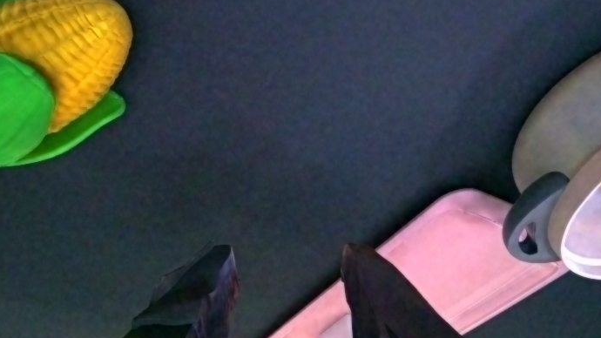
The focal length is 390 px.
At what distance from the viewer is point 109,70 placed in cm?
12.3

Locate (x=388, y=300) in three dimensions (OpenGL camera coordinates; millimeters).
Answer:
(17, -25, -74)

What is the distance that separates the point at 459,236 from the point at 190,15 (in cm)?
20.5

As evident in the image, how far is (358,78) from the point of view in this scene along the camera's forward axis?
0.554 ft

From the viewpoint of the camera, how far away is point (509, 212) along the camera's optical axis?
180 millimetres

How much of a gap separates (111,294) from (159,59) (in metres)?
0.162

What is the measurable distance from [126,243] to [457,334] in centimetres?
19.0

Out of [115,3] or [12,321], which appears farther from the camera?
[12,321]

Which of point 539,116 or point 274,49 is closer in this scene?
point 274,49

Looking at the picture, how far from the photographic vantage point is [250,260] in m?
0.236

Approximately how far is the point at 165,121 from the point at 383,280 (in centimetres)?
12.3

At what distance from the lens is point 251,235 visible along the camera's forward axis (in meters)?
0.222

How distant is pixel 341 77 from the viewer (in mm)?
167

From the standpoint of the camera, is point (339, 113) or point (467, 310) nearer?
point (339, 113)

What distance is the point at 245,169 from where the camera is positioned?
19.1 centimetres

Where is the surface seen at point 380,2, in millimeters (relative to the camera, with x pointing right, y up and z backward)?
(30, 63, -150)

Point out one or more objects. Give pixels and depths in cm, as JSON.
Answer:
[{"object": "pot", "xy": [565, 120], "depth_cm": 16.9}]

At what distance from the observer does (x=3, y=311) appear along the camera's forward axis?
231mm
